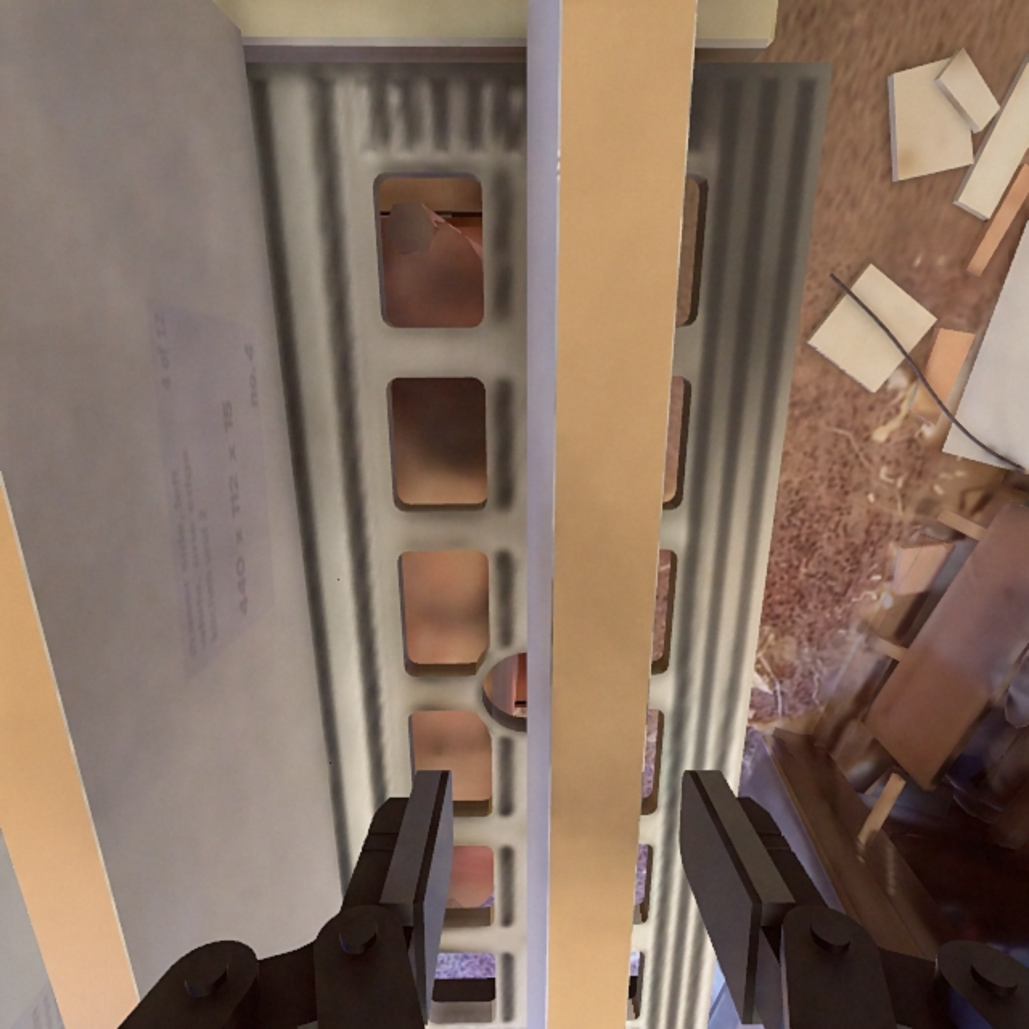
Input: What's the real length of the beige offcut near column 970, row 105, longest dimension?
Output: about 9.9 centimetres
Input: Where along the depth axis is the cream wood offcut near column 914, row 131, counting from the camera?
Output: about 90.6 centimetres
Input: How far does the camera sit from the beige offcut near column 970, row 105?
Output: about 88.4 centimetres
